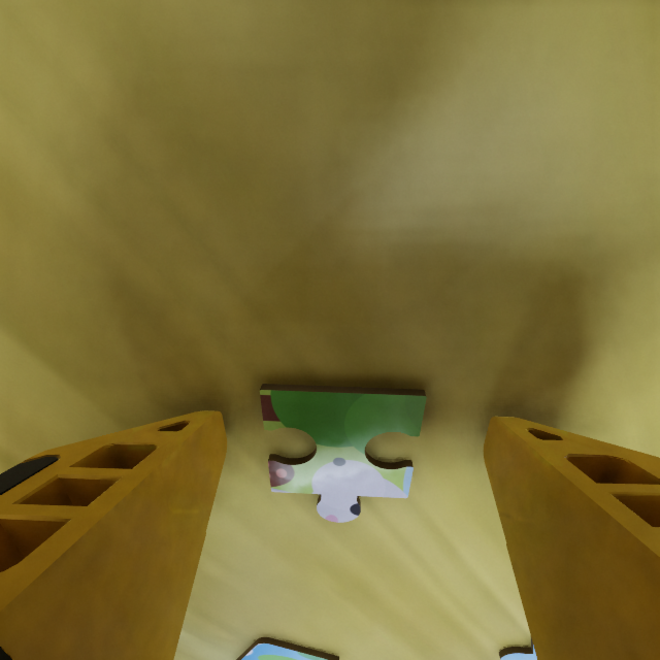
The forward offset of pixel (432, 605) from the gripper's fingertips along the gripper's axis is 8 mm.
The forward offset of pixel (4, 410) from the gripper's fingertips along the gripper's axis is 6 mm.
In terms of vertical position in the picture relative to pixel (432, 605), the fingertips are further up.
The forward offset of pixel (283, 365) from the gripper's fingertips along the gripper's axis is 5 mm.
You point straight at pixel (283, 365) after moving 18 mm to the left and 16 mm up.
